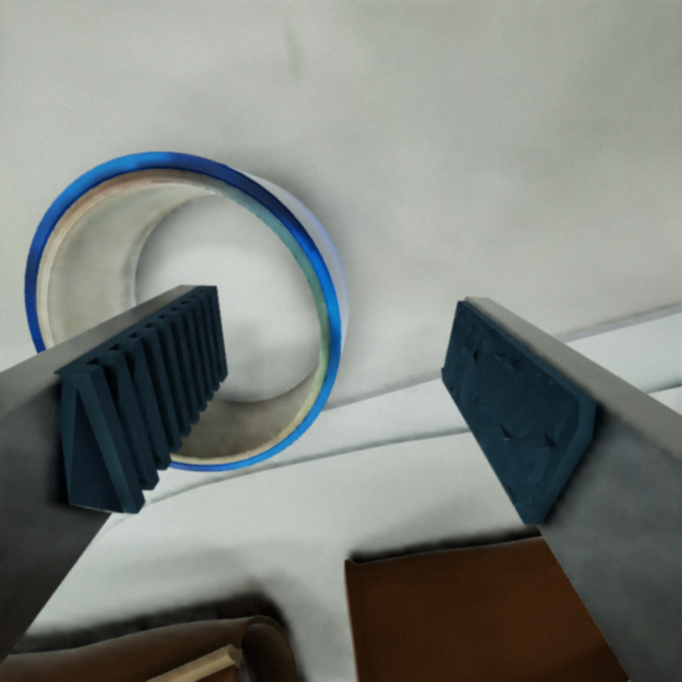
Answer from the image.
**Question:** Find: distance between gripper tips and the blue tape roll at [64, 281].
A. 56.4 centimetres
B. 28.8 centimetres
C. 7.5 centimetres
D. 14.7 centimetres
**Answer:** C. 7.5 centimetres

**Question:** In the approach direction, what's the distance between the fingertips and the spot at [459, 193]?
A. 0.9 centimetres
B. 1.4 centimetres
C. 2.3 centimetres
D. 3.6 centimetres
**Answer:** D. 3.6 centimetres

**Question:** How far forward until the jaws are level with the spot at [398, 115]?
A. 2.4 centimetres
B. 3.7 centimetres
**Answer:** B. 3.7 centimetres

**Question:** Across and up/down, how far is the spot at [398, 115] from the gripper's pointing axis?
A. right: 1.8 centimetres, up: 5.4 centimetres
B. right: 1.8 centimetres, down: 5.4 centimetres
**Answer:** A. right: 1.8 centimetres, up: 5.4 centimetres

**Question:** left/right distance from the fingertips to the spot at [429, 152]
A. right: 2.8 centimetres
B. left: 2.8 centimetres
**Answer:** A. right: 2.8 centimetres

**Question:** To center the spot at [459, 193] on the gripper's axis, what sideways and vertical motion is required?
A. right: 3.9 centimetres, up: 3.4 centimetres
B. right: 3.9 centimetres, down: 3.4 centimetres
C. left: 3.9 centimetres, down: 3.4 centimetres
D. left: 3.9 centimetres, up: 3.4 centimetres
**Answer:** A. right: 3.9 centimetres, up: 3.4 centimetres

